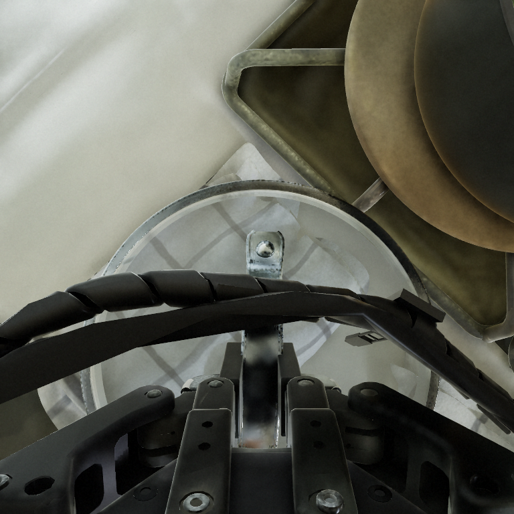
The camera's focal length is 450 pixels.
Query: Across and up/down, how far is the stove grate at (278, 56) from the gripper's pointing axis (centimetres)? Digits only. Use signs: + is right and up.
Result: (0.9, 13.5)
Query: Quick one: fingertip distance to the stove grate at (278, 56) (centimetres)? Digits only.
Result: 15.0
